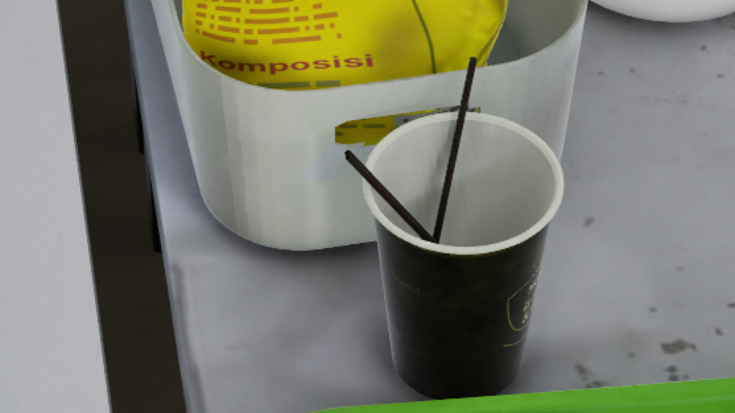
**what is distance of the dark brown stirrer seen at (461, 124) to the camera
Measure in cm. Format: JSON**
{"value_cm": 123}

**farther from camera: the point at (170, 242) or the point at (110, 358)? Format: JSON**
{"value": "point at (110, 358)"}

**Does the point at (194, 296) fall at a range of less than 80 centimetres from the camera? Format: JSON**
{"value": false}

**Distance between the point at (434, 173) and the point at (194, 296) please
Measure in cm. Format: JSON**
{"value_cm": 12}

